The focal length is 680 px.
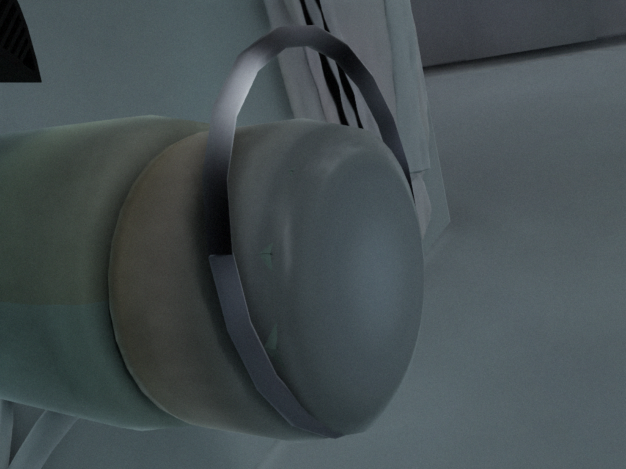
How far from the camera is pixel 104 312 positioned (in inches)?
5.42

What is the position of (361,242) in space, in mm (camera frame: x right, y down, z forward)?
(10, 2, 135)

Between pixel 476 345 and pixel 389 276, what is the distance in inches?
16.87

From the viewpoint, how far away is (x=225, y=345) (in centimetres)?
12.1

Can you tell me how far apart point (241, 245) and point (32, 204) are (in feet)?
0.178

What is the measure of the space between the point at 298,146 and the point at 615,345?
1.489 feet

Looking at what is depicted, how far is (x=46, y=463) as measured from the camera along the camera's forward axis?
0.321 metres

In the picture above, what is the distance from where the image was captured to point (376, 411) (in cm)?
14.3

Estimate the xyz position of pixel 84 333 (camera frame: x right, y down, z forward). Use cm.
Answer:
(-4.6, 2.0, 13.7)

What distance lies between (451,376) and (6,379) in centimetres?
40.6

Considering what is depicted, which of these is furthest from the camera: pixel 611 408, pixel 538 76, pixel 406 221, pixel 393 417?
pixel 538 76

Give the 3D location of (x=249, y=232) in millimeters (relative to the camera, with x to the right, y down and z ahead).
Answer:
(-11, 0, 119)

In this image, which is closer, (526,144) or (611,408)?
(611,408)

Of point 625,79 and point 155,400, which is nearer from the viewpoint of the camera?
point 155,400

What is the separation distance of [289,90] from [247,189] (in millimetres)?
372

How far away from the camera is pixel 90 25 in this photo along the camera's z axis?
1.143 ft

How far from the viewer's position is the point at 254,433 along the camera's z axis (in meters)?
0.138

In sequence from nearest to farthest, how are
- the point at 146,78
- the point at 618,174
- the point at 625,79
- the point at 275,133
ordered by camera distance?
the point at 275,133 < the point at 146,78 < the point at 618,174 < the point at 625,79

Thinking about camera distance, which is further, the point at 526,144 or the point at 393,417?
the point at 526,144

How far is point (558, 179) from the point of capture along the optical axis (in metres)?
0.860

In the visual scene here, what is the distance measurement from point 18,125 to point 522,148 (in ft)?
2.765

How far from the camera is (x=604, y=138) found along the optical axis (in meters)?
0.972

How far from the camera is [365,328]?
13.6 cm
